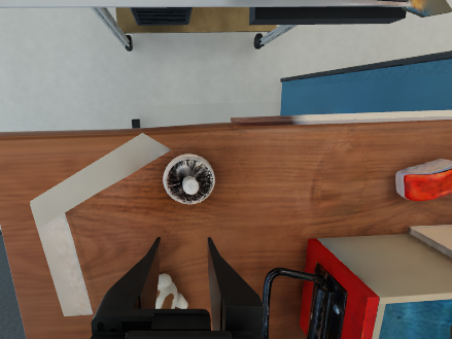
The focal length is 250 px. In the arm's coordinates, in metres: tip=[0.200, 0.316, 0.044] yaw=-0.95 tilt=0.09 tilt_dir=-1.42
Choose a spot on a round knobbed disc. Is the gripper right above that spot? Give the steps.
Round knobbed disc: at (186, 187)
Going straight down, the gripper lands at: (181, 217)
Error right in the image ≈ 0.003 m
Error up in the image ≈ 0.045 m
Image right, in the arm's axes = (cos(yaw), sin(yaw)) = (cos(-0.95), sin(-0.95)) = (0.582, -0.813)
Image up, in the arm's axes = (-sin(yaw), cos(yaw)) = (0.813, 0.582)
Move = error right * image right + error up * image up = 0.003 * (0.582, -0.813) + 0.045 * (0.813, 0.582) = (0.038, 0.024) m
New position = tip + move = (0.200, 0.316) + (0.038, 0.024) = (0.238, 0.340) m
Distance to move = sqrt(0.038^2 + 0.024^2) = 0.045 m
Lined up (within 0.02 m)? 0.045 >= 0.02, so no
